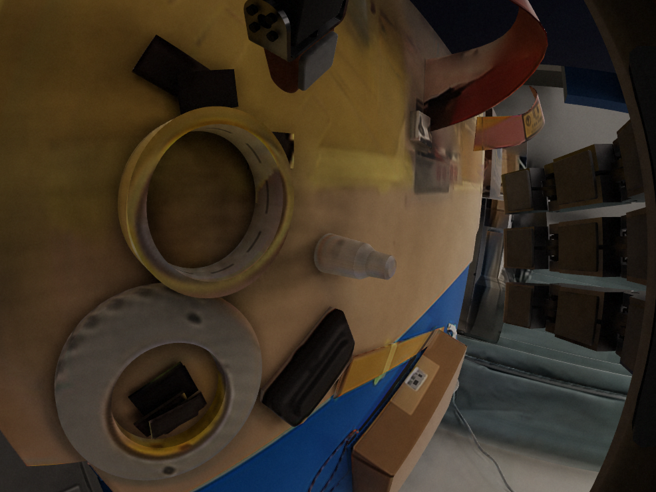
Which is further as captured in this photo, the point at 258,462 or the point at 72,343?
the point at 258,462

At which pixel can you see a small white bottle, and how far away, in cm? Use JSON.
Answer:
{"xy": [329, 253], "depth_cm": 21.6}

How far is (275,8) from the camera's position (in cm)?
6.6

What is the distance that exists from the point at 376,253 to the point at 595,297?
0.477 ft

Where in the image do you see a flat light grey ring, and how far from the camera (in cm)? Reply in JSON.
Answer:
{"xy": [141, 327], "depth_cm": 11.7}

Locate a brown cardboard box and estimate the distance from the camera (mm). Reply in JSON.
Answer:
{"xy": [414, 422], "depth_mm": 436}

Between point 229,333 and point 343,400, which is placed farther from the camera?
point 343,400

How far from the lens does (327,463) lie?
340 millimetres

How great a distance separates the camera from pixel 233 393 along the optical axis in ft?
0.56

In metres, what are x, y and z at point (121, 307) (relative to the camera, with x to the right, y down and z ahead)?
(-0.095, 0.028, 0.108)

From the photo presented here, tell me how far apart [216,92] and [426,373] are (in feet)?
1.94

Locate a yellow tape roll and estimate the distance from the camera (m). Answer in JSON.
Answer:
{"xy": [259, 157], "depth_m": 0.150}

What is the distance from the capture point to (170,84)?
0.370 feet

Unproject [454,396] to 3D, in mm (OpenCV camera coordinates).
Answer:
(404, 481, 787)

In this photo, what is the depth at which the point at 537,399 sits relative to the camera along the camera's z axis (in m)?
0.66

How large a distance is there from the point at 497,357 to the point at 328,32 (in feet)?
3.48

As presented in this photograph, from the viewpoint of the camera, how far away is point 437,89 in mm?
337

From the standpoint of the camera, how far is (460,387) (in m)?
0.81

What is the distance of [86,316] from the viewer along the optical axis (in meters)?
0.10

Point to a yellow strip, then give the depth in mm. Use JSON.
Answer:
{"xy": [391, 356], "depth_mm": 404}

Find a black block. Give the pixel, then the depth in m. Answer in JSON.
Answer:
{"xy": [289, 393], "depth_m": 0.203}

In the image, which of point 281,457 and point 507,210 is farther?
point 281,457

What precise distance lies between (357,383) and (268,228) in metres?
0.26
